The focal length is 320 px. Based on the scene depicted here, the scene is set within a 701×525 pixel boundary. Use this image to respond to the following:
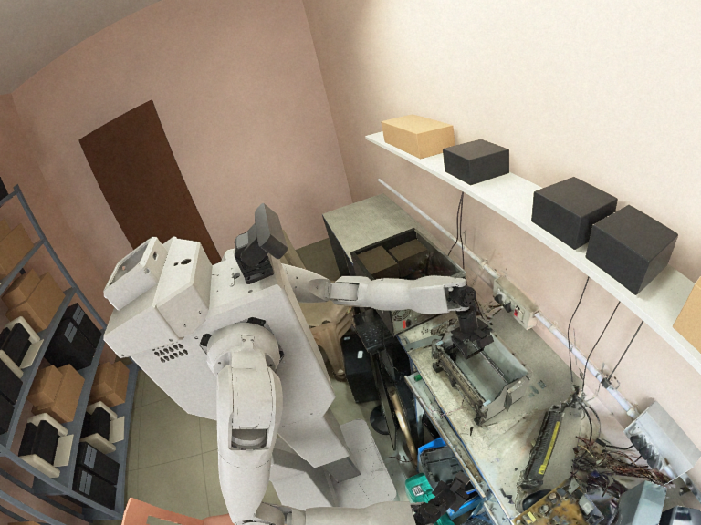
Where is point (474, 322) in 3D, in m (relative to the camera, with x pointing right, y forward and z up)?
(0.364, 0.894, -0.176)

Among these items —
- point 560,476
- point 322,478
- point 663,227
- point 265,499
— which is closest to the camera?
point 663,227

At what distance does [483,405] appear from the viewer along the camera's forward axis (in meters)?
0.811

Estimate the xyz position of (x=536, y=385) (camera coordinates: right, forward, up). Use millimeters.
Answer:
(640, 932, -423)

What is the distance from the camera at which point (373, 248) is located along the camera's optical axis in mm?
1510

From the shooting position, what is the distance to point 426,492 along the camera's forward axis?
116.2 centimetres

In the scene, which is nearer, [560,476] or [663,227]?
[663,227]

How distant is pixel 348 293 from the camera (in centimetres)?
110.9

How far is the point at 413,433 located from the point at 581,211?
1.544 meters

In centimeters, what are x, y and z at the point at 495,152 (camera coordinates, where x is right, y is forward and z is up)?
(44.7, 89.2, 34.0)

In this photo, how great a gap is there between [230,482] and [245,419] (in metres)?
0.195

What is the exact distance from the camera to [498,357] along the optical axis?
3.031ft

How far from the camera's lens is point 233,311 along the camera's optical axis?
1.926 feet

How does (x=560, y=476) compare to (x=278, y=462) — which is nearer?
(x=560, y=476)

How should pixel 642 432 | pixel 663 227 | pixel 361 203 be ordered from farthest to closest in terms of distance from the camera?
1. pixel 361 203
2. pixel 642 432
3. pixel 663 227

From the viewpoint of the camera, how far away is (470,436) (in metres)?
0.864

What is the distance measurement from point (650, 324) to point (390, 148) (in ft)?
3.956

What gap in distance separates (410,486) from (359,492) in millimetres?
243

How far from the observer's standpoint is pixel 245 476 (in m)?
0.517

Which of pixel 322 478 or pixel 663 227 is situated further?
pixel 322 478

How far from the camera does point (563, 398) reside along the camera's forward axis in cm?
85.6

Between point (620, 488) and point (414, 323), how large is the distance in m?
0.996

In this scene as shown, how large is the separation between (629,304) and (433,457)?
3.685 feet
